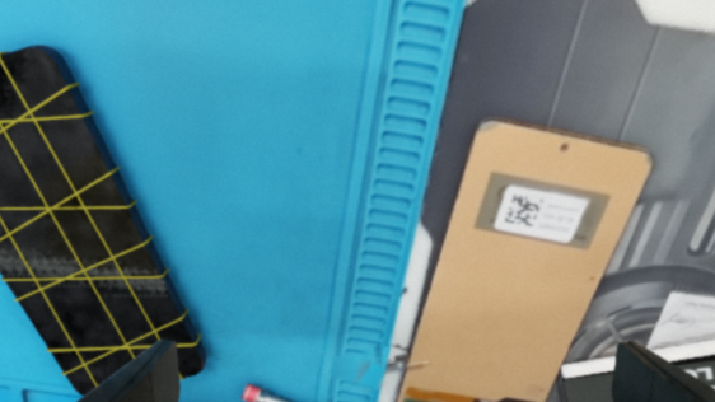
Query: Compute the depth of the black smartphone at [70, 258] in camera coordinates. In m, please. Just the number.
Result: 0.260
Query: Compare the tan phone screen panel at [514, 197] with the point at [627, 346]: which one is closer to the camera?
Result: point at [627, 346]
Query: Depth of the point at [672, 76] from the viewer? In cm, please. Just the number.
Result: 23.6
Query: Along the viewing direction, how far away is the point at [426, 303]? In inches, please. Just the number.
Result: 10.5
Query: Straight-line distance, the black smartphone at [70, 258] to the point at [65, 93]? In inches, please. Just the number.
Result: 2.9
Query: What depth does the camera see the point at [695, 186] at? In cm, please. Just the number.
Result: 24.9
